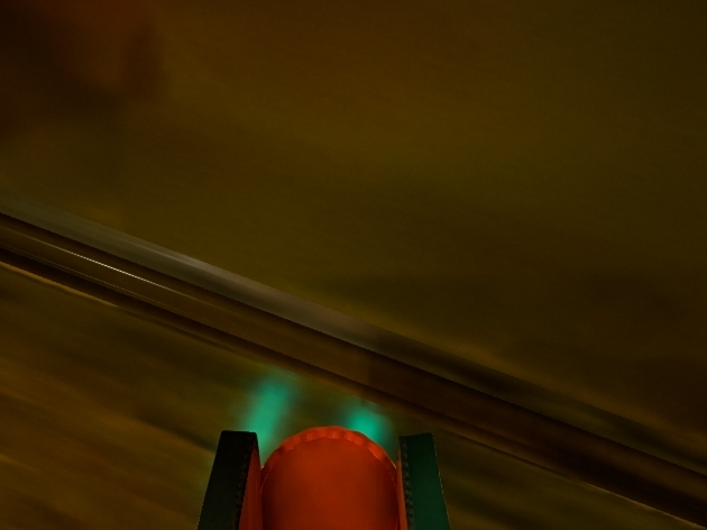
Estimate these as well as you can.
Q: What is the true 3D distance from the orange disc at pixel (317, 490) to point (295, 451)? (in meters) Number only.
A: 0.009
Q: What is the true 3D distance from point (379, 265) to point (136, 460)? (in meters) Number only.
A: 0.132
Q: What is the true 3D distance from point (484, 241) to point (71, 285)? (in meters) Number only.
A: 0.114
